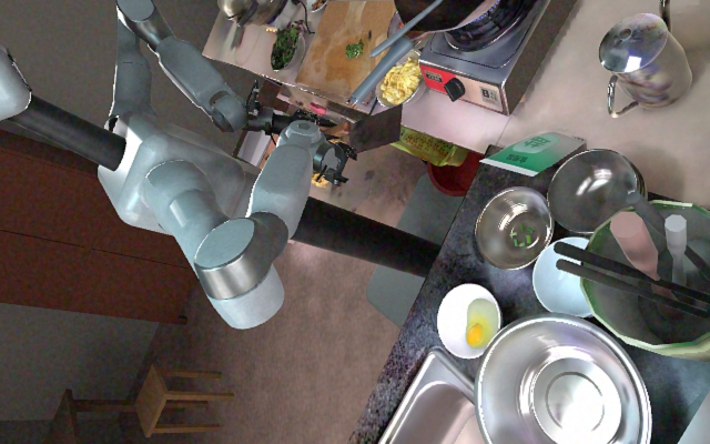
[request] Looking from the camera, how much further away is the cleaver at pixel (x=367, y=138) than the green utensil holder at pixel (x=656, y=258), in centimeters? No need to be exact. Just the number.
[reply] 66
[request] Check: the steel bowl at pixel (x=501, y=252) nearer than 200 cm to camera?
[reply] yes
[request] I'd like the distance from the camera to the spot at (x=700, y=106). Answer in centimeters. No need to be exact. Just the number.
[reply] 84
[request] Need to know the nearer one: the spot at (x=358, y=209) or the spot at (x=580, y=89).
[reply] spot at (x=580, y=89)
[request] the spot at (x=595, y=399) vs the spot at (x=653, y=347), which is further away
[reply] spot at (x=595, y=399)
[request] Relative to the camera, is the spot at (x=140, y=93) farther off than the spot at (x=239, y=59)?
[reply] no
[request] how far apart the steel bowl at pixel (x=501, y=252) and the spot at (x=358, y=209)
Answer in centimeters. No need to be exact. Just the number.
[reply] 158
